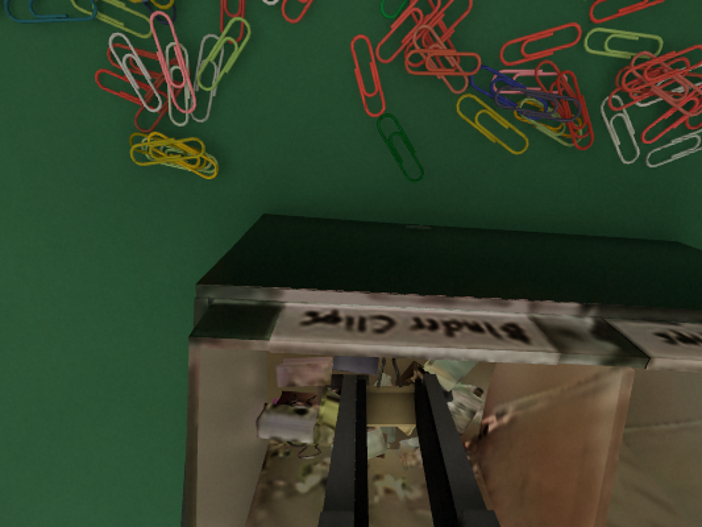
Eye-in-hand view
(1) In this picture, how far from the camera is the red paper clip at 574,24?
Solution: 12.4 centimeters.
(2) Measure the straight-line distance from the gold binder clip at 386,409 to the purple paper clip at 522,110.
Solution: 11.4 centimeters.
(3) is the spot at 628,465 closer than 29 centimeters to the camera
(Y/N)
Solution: Y.
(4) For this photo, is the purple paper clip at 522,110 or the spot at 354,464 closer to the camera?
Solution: The spot at 354,464.
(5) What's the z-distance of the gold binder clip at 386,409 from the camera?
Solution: 11.5 centimeters.
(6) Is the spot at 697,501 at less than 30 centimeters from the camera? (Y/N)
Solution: Y.
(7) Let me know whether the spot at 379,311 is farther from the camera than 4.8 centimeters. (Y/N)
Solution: Y.
